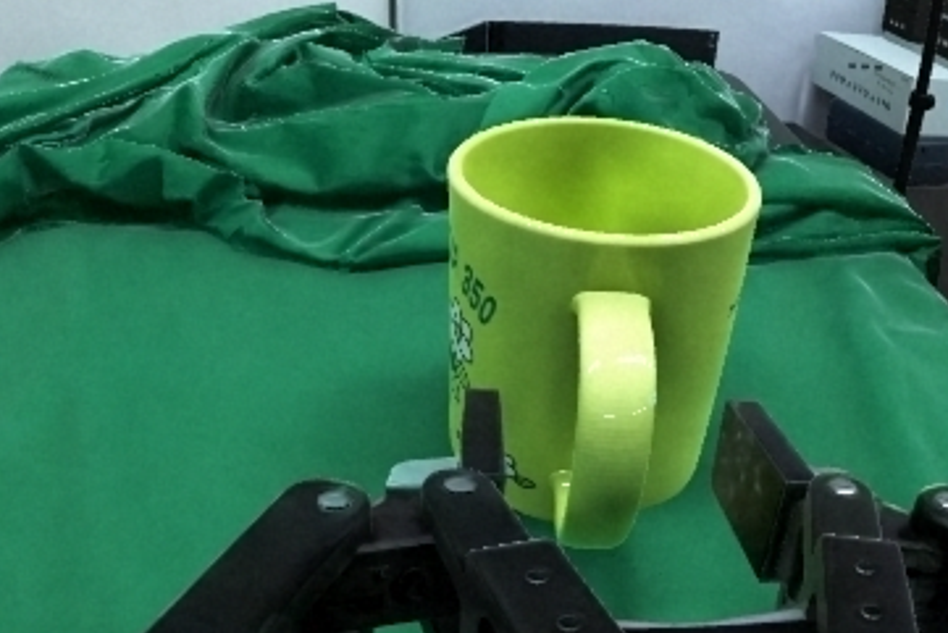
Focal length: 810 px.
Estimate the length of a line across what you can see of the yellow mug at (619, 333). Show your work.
Actual size ~ 7.7 cm
Opposite edges: (449, 333), (730, 333)
Apparent size = 730 - 449 = 281 px
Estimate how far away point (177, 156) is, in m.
0.379
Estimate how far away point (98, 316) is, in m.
0.307
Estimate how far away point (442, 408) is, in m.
0.275
